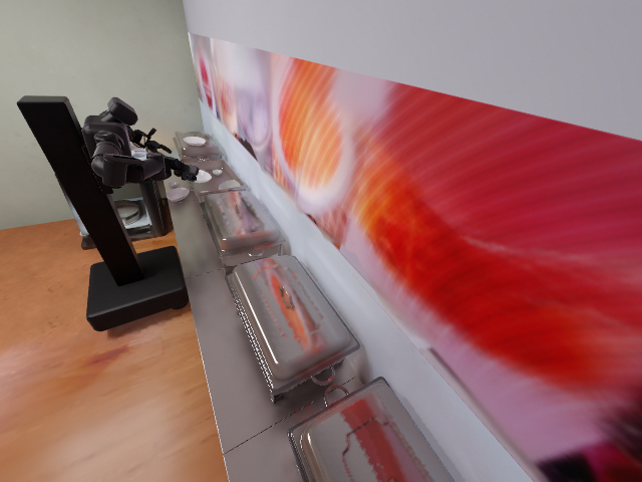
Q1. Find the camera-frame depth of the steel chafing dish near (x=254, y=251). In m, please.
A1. 1.27 metres.

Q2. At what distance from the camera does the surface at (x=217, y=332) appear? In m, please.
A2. 1.09 metres.

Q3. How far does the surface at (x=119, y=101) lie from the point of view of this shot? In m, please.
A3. 1.31 metres.

